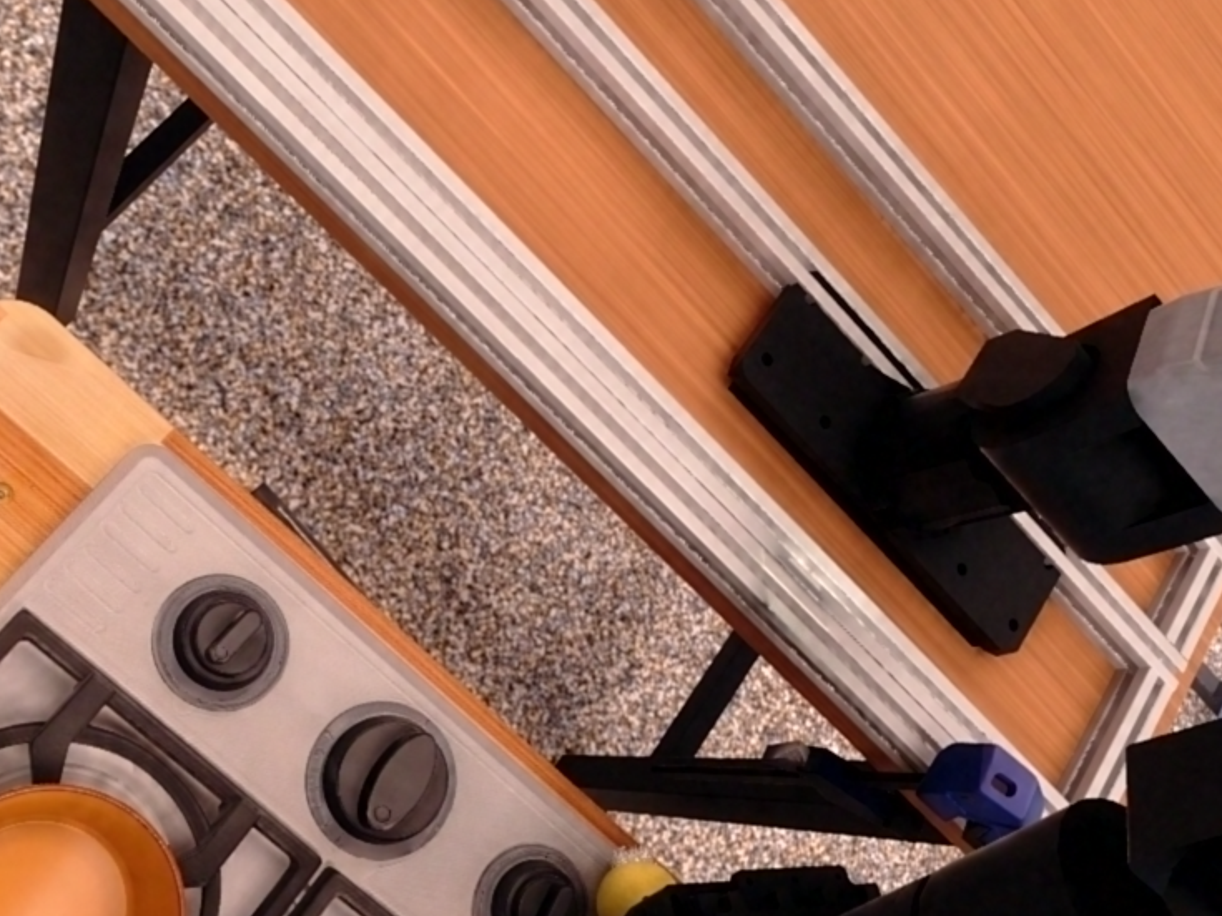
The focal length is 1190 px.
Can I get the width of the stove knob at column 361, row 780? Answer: roughly 4.7 cm
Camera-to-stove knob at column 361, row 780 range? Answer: roughly 42.7 cm
